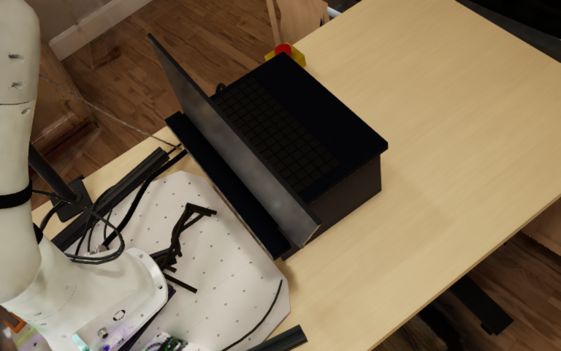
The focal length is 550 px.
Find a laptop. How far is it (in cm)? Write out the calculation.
Position in the image: (316, 141)
Edge pixels: (151, 43), (323, 194)
Size in the image = √((323 - 151)² + (194 - 43)²) = 229 px
True size ≈ 37.6 cm
Distance = focal length · true size / size in the image = 550 · 37.6 / 229 = 90.3 cm
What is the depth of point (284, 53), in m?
1.11
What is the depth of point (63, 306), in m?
0.83
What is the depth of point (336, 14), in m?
1.67
